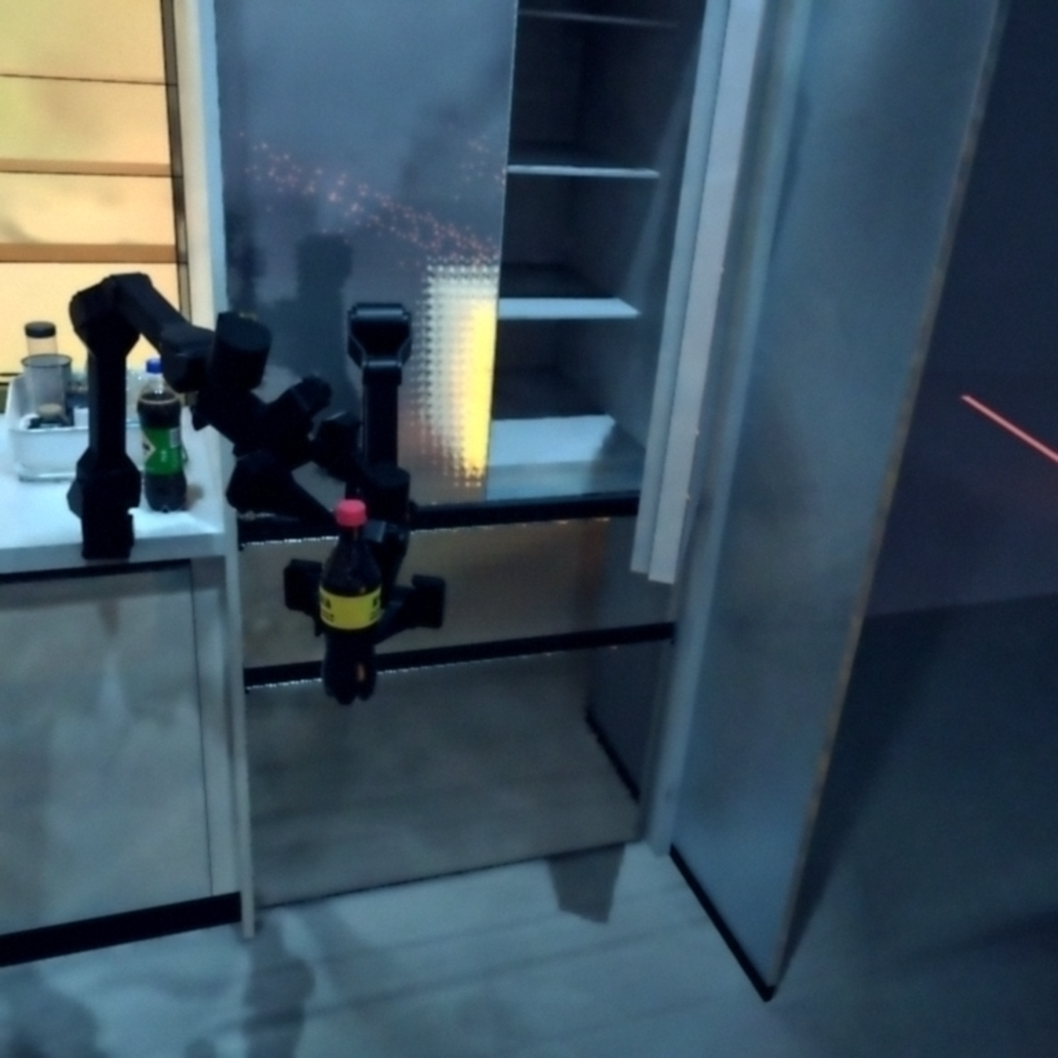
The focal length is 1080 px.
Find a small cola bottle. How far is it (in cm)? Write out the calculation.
Location: (350, 670)
Edges: (321, 615), (378, 615)
Size in the image = 378 − 321 = 57 px
Actual size ≈ 6.2 cm
Distance from the camera = focal length × actual size / size in the image = 1080 × 6.2 / 57 = 117.5 cm
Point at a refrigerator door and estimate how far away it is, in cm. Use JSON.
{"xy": [688, 369], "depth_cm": 147.8}
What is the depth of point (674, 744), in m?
2.152
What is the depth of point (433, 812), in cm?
209.5
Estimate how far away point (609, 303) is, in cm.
205.3
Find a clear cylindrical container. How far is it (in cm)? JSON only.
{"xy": [44, 372], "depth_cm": 182.1}
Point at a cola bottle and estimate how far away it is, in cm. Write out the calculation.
Location: (170, 481)
Edges: (157, 374), (164, 506)
Size in the image = √((164 − 157)² + (506 − 374)²) = 132 px
Actual size ≈ 20.3 cm
Distance from the camera = focal length × actual size / size in the image = 1080 × 20.3 / 132 = 166.1 cm
